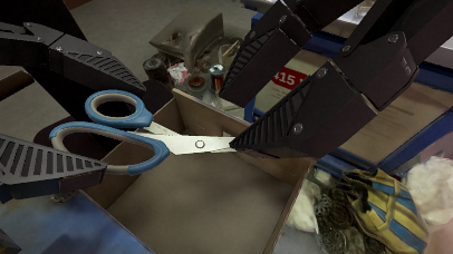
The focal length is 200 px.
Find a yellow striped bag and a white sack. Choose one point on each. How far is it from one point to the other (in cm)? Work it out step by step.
Yellow striped bag: pixel (381, 195), depth: about 71.0 cm
White sack: pixel (439, 199), depth: about 70.4 cm
Gap in the image plane: about 20.2 cm
Depth gap = 71.0 - 70.4 = 0.6 cm
Total distance = sqrt(gap in the image plane^2 + depth gap^2) = sqrt(20.2^2 + 0.6^2) = 20.2 cm
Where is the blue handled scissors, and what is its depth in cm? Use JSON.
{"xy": [167, 138], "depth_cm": 16.7}
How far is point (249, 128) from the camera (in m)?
0.120
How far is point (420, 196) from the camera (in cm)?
78.3
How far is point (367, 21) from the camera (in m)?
0.080
